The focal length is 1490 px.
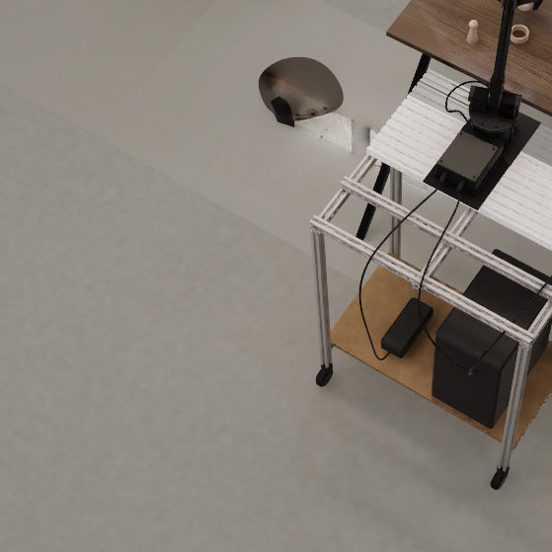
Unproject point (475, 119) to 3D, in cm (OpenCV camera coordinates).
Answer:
(39.6, -31.0, 296.4)

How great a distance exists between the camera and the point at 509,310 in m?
3.115

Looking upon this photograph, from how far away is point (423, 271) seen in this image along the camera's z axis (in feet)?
9.588

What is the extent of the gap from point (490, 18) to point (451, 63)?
14.7cm

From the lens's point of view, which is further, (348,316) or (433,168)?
(348,316)

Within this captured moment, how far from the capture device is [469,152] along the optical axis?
2.966 m

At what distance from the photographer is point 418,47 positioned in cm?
316.3

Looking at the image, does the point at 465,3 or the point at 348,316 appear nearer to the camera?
the point at 465,3

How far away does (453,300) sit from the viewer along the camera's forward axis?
9.392ft

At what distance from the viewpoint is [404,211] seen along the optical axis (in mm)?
2975

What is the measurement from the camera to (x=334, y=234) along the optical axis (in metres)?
2.953

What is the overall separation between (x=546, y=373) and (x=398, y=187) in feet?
1.783

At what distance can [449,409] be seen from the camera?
10.956ft

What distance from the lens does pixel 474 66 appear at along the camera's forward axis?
3.127 meters

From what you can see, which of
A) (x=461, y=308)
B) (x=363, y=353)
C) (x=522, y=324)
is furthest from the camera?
(x=363, y=353)

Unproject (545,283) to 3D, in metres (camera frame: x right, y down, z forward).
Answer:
(0.516, 0.015, 2.857)

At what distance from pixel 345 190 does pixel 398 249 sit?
0.559 m

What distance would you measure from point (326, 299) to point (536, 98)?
0.622m

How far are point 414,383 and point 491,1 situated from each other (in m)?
0.863

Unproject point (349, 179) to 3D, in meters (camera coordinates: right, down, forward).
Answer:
(0.147, -0.195, 3.015)

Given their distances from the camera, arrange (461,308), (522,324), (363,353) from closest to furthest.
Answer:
(461,308) → (522,324) → (363,353)

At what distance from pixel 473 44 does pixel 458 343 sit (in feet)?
2.073
